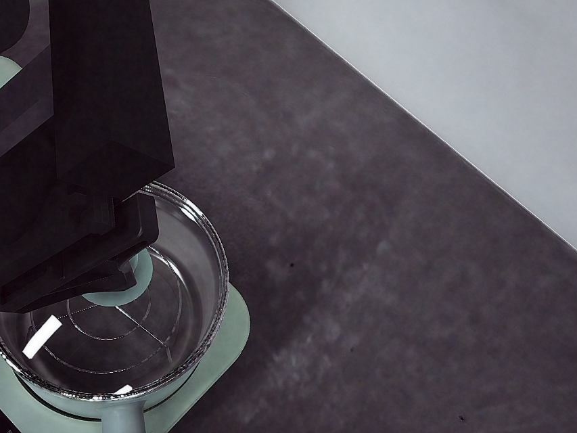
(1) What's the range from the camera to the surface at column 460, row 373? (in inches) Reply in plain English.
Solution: The surface at column 460, row 373 sits about 21.8 inches away.
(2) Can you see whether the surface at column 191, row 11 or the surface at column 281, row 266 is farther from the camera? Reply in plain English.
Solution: The surface at column 191, row 11 is farther.
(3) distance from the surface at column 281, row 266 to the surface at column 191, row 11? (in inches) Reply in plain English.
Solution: About 14.2 inches.
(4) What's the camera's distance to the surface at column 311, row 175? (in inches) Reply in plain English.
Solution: Estimated at 24.4 inches.
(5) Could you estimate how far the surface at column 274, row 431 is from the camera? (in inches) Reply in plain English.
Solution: That's 18.8 inches.
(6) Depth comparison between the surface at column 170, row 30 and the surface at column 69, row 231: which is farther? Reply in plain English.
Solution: Looks like the surface at column 170, row 30.
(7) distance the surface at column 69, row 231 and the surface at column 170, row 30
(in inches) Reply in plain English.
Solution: Around 20.3 inches.
